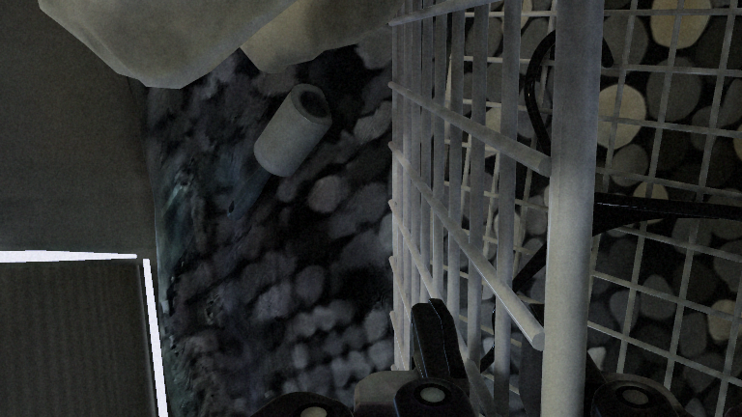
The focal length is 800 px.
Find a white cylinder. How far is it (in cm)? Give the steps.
Location: (287, 126)
Edges: (256, 141), (296, 168)
Size in the image = √((296 − 256)² + (168 − 141)²) = 48 px
True size ≈ 5.9 cm
Distance = focal length × true size ÷ size in the image = 800 × 5.9 ÷ 48 = 98.3 cm
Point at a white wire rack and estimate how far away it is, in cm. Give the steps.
Location: (733, 13)
Edges: (668, 8), (668, 186)
Size in the image = 186 − 8 = 178 px
True size ≈ 8.5 cm
Distance = focal length × true size ÷ size in the image = 800 × 8.5 ÷ 178 = 38.2 cm
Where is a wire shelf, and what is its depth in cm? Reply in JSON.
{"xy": [573, 199], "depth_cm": 11.5}
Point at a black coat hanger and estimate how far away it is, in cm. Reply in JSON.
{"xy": [623, 214], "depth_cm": 39.8}
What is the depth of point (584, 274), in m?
0.117
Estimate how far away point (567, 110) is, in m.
0.113
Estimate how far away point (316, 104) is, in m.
0.950
